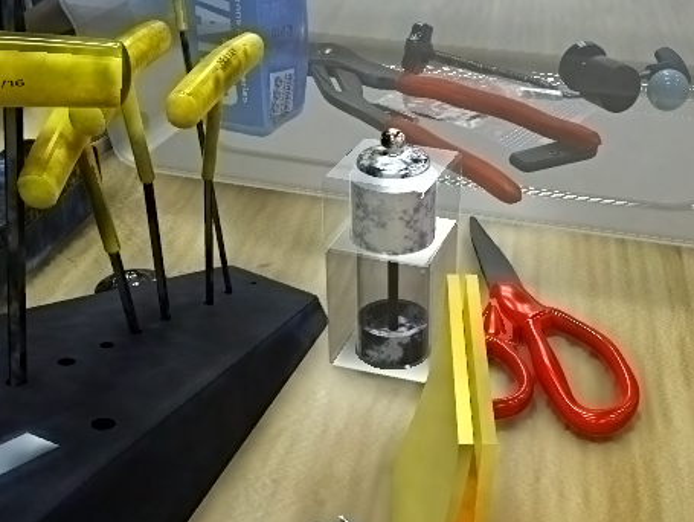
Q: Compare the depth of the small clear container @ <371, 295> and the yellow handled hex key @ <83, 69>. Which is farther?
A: Between the small clear container @ <371, 295> and the yellow handled hex key @ <83, 69>, the one lying at greater depth is the small clear container.
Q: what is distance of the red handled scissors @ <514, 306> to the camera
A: From the viewpoint of this photo, the red handled scissors @ <514, 306> is 16.2 inches away.
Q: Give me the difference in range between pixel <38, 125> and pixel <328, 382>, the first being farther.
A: Pixel <38, 125> is more remote from the camera than pixel <328, 382> by 9.0 inches.
